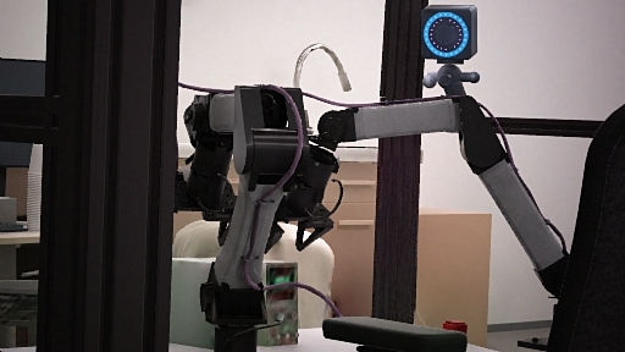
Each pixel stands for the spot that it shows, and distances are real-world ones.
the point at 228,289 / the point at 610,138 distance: 2.0 ft
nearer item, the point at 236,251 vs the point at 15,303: the point at 236,251
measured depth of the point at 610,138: 7.2 ft
